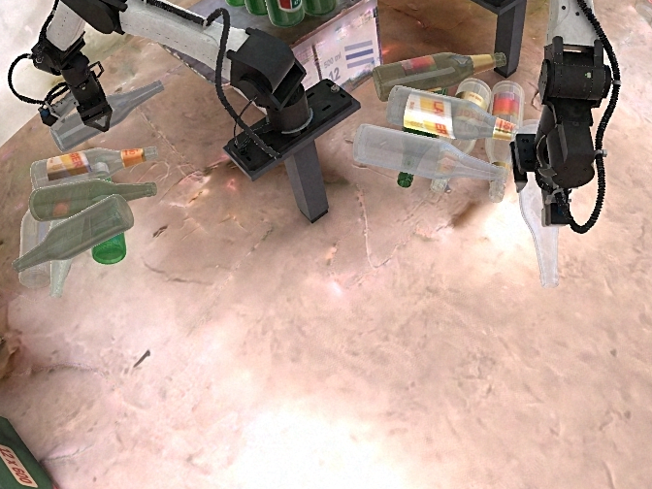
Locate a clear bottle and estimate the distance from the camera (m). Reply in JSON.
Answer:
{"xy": [423, 158], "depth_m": 0.920}

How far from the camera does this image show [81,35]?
0.89 meters

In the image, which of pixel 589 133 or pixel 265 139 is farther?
pixel 265 139

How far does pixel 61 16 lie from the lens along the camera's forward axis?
0.79 metres

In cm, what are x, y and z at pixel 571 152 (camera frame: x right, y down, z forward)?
(29.3, -10.5, 59.4)

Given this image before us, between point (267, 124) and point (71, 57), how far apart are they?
462mm

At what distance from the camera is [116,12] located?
2.289 feet

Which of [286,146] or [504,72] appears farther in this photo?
[504,72]

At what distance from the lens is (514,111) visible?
1.00 metres

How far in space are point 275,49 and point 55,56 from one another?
0.48 m

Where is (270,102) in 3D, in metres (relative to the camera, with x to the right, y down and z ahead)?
(-0.074, -0.194, 0.720)

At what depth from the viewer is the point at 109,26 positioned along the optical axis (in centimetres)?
71.6

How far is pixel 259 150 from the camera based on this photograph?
0.78m

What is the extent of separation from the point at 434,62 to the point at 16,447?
41.61 inches

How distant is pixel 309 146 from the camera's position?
33.27 inches

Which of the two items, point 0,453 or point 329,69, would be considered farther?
point 329,69

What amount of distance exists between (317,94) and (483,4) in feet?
1.29

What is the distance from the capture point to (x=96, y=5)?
682 mm
